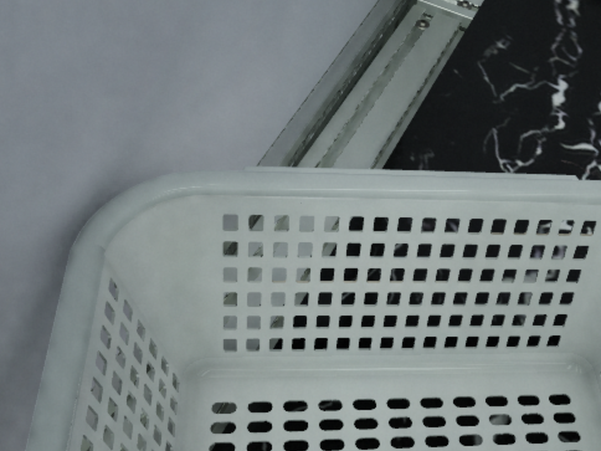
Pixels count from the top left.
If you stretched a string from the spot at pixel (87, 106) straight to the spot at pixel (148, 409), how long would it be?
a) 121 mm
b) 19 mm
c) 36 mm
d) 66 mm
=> a)
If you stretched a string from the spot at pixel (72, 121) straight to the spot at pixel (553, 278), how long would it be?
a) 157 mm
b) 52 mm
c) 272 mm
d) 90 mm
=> c)
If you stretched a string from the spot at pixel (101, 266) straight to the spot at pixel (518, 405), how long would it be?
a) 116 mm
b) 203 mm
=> b)
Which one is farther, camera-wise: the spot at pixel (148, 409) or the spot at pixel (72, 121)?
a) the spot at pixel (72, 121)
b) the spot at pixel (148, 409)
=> b)
